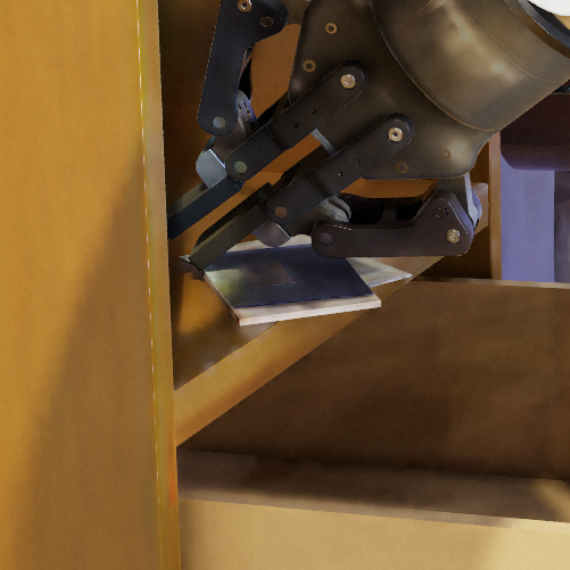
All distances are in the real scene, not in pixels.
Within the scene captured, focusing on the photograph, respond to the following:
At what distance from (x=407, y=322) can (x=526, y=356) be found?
5.5 centimetres

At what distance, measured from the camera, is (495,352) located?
3.787ft

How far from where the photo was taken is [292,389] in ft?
3.922

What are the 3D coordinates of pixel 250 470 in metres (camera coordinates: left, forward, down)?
(0.015, 1.188, 0.083)

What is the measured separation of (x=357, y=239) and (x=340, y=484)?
22.5 centimetres

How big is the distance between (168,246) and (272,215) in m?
0.094

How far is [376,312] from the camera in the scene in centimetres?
117.1

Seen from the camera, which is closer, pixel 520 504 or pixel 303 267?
pixel 303 267

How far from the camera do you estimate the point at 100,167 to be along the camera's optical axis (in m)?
0.823

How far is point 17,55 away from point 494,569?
21.8cm

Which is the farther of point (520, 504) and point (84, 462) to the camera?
point (520, 504)

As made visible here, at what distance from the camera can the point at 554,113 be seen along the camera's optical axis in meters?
2.189

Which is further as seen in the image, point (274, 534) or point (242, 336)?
point (242, 336)

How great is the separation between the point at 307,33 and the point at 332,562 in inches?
7.76

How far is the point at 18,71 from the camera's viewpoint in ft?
2.708

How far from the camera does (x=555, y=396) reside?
114.9cm

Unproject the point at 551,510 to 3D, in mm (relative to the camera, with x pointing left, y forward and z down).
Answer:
(-112, 1117, 95)

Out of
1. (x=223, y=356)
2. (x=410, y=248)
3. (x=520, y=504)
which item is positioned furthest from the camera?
(x=520, y=504)

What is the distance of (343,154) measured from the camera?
94.4cm

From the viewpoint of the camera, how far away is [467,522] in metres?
0.827

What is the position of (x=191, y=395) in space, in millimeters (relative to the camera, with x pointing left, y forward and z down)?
(30, 864, 36)

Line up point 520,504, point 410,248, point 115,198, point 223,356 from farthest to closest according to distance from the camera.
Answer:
point 520,504 > point 410,248 > point 223,356 > point 115,198

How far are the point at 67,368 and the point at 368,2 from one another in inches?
6.96
